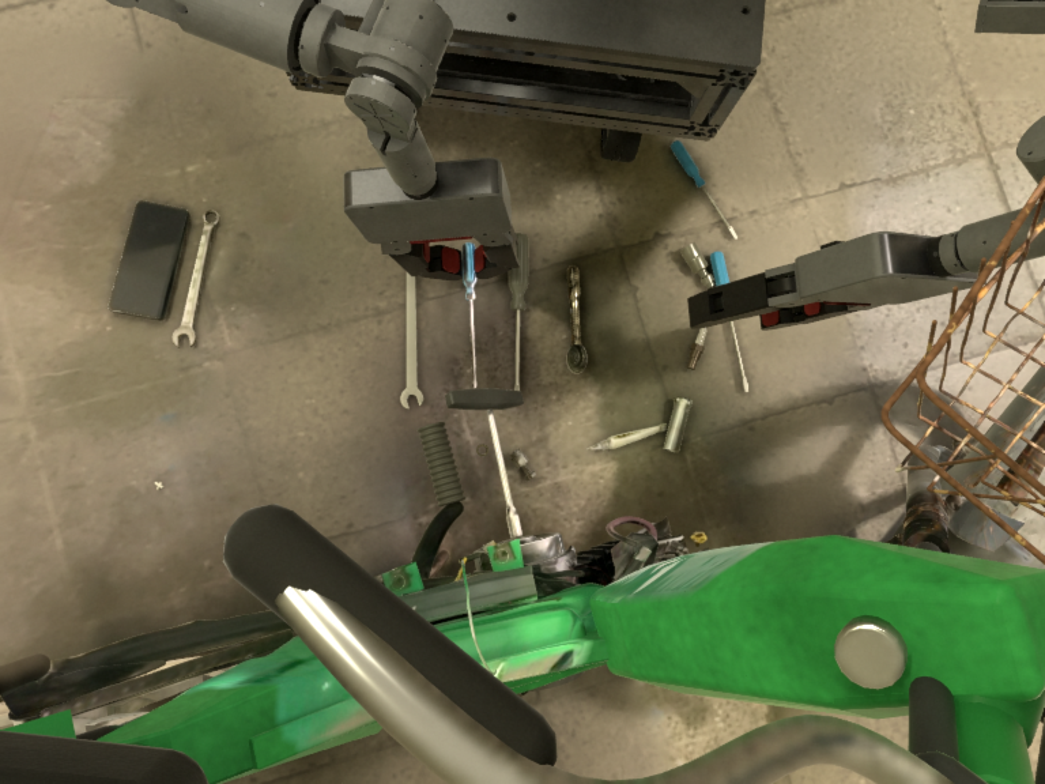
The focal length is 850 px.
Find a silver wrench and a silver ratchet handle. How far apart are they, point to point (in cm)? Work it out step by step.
Silver wrench: at (196, 290), depth ≈ 121.3 cm
Silver ratchet handle: at (580, 361), depth ≈ 121.1 cm
Offset in the image plane ≈ 55.7 cm
Depth offset = 121.3 - 121.1 = 0.2 cm
Total distance = √(offset in the image plane² + depth offset²) = √(55.7² + 0.2²) = 55.7 cm
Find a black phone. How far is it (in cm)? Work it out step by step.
Position in the image: (150, 296)
Edge pixels: (135, 317), (162, 204)
Size in the image = √((162 - 135)² + (317 - 204)²) = 116 px
Actual size ≈ 16.7 cm
Distance from the camera = focal length × actual size / size in the image = 850 × 16.7 / 116 = 122.4 cm
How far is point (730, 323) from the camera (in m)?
1.240
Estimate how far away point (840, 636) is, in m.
0.511
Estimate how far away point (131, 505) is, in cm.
118.3
